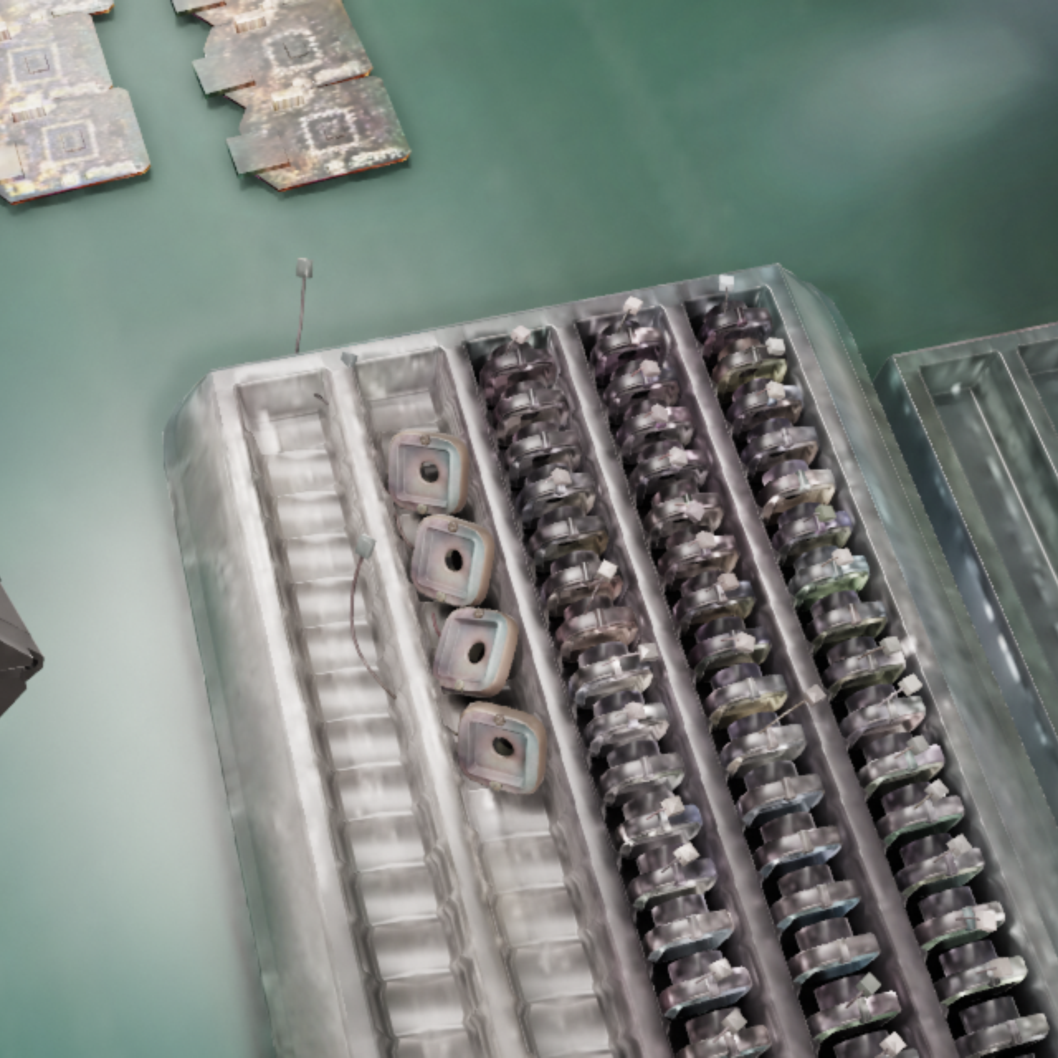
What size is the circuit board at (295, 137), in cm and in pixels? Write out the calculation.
Real size ≈ 6.2 cm
Endpoints: (229, 154), (394, 112)
Apparent size = √((394 − 229)² + (154 − 112)²) = 170 px
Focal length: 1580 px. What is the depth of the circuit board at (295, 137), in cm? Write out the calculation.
Depth = focal length × real size / apparent size = 1580 × 6.2 / 170 = 57.6 cm
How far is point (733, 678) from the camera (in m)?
0.438
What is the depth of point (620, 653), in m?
0.439
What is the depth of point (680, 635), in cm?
45.8
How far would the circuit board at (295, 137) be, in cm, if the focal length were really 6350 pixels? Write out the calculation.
Depth = focal length × real size / apparent size = 6350 × 6.2 / 170 = 231.6 cm
